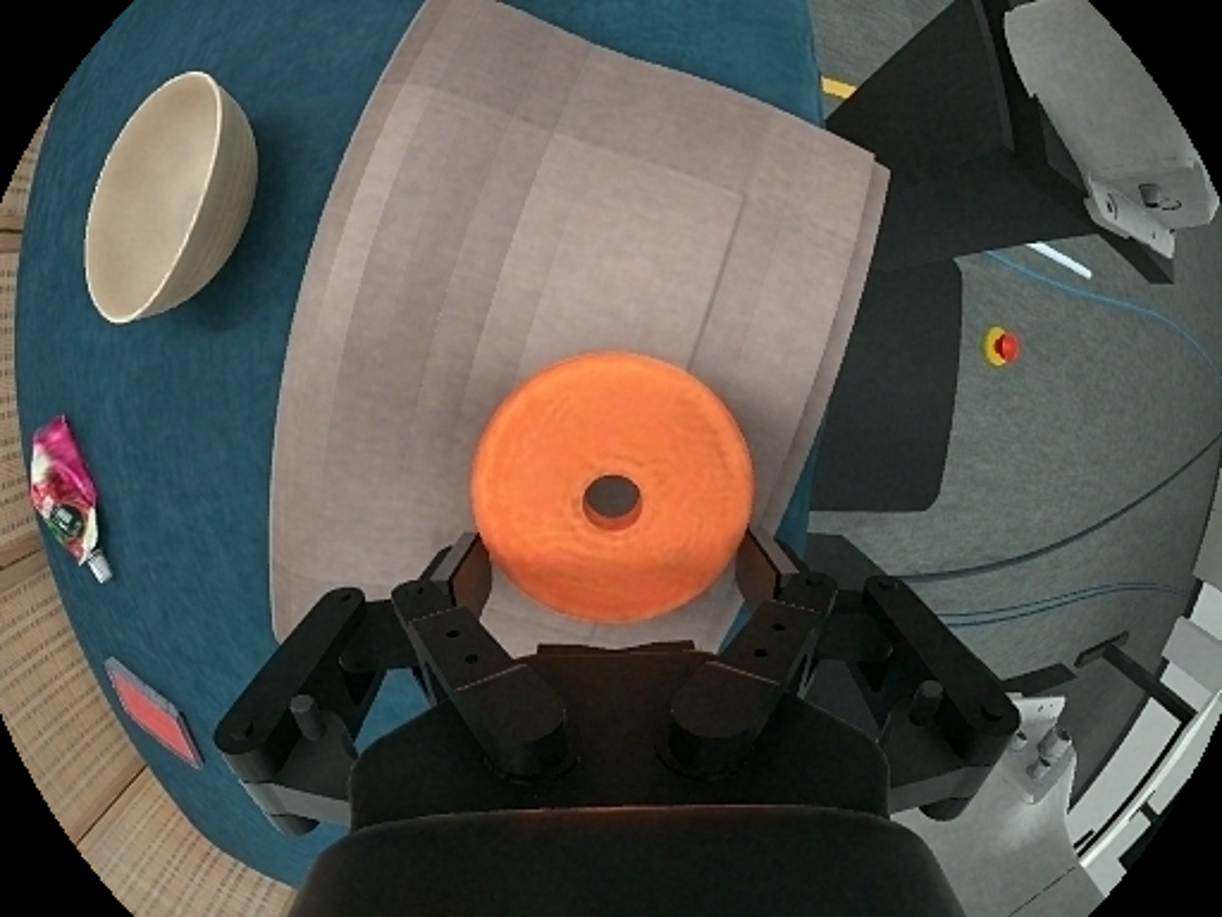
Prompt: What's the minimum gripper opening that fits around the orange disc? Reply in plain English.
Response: My estimate is 0.084 m.

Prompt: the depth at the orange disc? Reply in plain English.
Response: Approximately 0.127 m.

